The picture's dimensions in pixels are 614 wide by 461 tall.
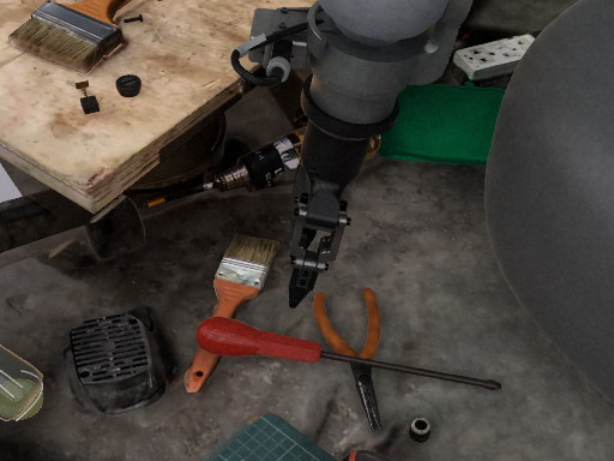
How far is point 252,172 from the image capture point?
3.493 ft

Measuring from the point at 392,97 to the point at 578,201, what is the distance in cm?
18.1

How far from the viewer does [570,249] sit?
80.1 centimetres

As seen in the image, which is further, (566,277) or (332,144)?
(566,277)

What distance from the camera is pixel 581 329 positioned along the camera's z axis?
0.824 metres

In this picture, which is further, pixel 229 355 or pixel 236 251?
pixel 236 251

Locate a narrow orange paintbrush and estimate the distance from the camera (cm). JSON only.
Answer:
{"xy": [236, 270], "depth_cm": 100.0}

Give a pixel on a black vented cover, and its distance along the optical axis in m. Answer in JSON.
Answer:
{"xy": [107, 363], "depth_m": 0.888}

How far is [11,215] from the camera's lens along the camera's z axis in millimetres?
922

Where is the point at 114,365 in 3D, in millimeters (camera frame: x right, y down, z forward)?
(-169, 119, 886)

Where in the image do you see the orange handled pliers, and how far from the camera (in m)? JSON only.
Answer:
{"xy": [361, 371], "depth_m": 0.913}

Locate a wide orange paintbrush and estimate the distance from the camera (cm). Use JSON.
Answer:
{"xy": [76, 45], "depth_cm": 96.8}

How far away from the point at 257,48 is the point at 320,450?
0.372 m

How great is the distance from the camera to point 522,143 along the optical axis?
2.768ft

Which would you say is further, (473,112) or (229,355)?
(473,112)

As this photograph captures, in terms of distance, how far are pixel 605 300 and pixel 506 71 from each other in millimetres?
519

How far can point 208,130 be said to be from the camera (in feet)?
3.722

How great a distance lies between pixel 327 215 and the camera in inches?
29.68

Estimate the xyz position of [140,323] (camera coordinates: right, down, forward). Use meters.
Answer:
(-0.153, 0.086, 0.930)

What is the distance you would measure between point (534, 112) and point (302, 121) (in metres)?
0.350

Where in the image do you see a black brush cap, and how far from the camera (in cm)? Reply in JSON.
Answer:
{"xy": [132, 87], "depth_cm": 92.9}

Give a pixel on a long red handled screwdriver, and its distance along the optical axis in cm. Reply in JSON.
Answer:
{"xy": [210, 331], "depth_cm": 90.6}

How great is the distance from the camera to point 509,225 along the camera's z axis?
2.885 feet
